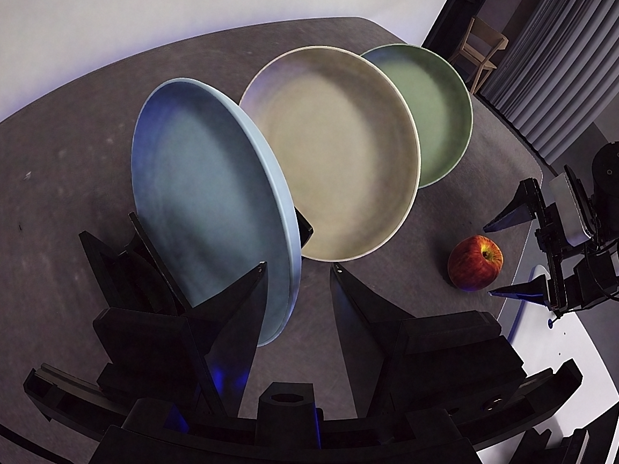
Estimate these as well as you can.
Question: Which way is the red apple at pixel 475,265 from the fingertips, left or right, and how far?
Answer: 20.4 cm right

Question: Which side would I find the black plate rack at pixel 125,275 on relative to my fingers, left or right?
Answer: left

Question: how far left-right is the spot at 83,254 relative to the hand
Answer: 24.0 cm left

Question: To get the tool pointing straight at the spot at 346,129, which way do I go and by how much?
Answer: 4.1 cm right / 6.1 cm up

Question: If I want the fingers aimed exactly at the spot at 90,367, how do I shift them without going forward?
Answer: 20.8 cm left / 13.2 cm down

Question: Give the vertical distance between the gripper's pointing direction and the black plate rack at pixel 125,275 in the hand-mounted camera view.
Answer: 5.6 cm down

